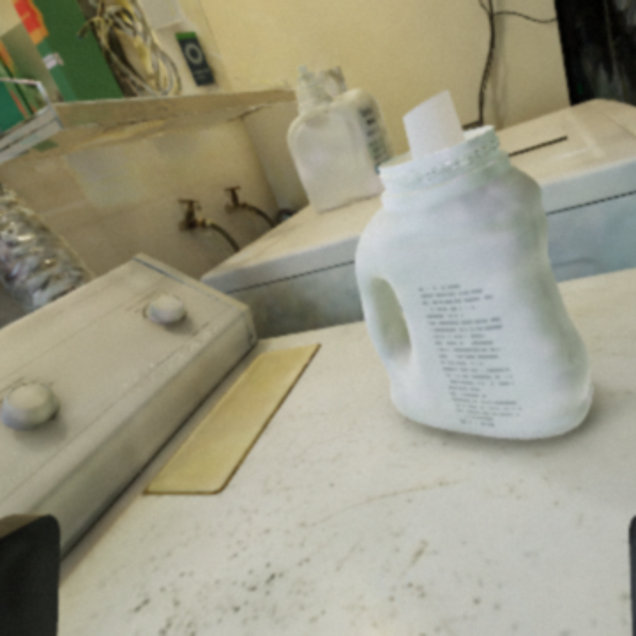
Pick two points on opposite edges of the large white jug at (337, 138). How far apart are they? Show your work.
Real size: about 26.5 cm
Opposite edges: (316, 69), (357, 202)
Apparent size = sqrt((357 - 316)^2 + (202 - 69)^2) = 139 px
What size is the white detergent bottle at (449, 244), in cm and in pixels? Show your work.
Real size: about 20.6 cm
Opposite edges: (411, 111), (505, 437)
Apparent size = sqrt((505 - 411)^2 + (437 - 111)^2) = 339 px
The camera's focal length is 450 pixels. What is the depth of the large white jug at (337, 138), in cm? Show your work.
Distance = focal length * real size / apparent size = 450 * 26.5 / 139 = 85.8 cm
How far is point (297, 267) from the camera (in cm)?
67.3
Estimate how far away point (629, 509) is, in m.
0.227
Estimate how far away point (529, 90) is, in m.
1.144
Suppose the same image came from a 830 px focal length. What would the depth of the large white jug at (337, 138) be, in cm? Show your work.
Distance = focal length * real size / apparent size = 830 * 26.5 / 139 = 158.2 cm
